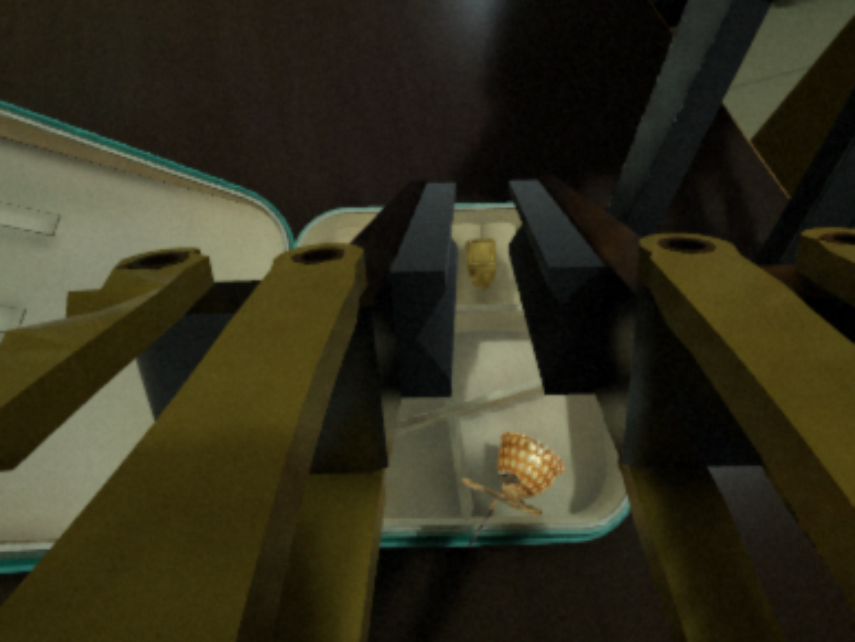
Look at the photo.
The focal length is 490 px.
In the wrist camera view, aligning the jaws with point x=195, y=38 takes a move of 127 mm to the left and 54 mm up.
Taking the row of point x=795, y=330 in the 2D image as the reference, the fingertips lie above it.
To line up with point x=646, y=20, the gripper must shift right.
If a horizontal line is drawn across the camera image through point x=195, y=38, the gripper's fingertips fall below it.
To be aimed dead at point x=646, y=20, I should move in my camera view up.
